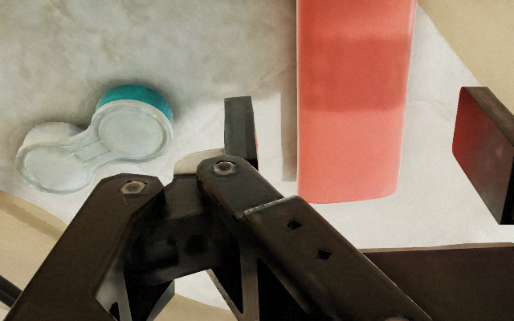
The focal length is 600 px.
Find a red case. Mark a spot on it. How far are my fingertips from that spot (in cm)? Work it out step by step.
Where the fingertips would meet: pixel (351, 116), depth ≈ 17.4 cm
Red case: pixel (365, 106), depth ≈ 20.7 cm
Forward = object depth - fingertip depth = 20.7 - 17.4 = 3.3 cm
Right of the fingertips ≈ 1.0 cm
Down from the fingertips ≈ -0.6 cm
Straight-line distance = sqrt(forward^2 + right^2 + down^2) = sqrt(3.3^2 + 1.0^2 + (-0.6)^2) = 3.5 cm
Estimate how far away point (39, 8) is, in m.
0.192
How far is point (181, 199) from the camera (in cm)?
12.4
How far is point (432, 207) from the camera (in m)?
0.275
